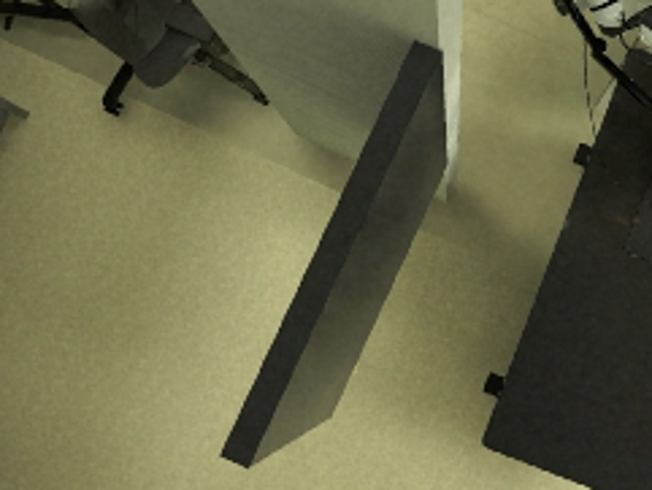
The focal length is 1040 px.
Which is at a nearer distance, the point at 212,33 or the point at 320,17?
the point at 320,17

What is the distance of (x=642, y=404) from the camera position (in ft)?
8.158

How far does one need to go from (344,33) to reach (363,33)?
7.1 centimetres

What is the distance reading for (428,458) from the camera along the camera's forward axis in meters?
3.362

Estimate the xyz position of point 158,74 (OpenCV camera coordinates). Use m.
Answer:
(-0.470, -0.482, 3.041)

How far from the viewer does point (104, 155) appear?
358.6cm

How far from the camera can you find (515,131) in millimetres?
3424

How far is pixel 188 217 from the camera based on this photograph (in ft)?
11.589

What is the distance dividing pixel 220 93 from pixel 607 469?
1.824 meters

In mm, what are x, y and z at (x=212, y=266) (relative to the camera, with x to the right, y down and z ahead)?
(-370, 72, 3507)

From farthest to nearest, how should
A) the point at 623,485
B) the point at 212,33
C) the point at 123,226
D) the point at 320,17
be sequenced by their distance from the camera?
the point at 123,226 → the point at 212,33 → the point at 623,485 → the point at 320,17

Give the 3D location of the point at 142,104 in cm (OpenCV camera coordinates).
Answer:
(-60.7, -46.8, 358.7)

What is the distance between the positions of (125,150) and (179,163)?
0.612ft

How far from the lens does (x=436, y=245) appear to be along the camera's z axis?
3.422 metres

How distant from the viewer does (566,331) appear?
252.5 cm

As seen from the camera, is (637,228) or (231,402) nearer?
(637,228)

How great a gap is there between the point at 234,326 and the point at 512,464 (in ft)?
3.327

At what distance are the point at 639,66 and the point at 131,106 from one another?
176.1cm

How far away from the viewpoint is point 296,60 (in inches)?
88.13

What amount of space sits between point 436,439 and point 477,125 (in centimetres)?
104.1

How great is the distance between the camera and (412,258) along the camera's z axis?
3428mm

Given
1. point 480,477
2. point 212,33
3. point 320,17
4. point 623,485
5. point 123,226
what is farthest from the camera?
point 123,226
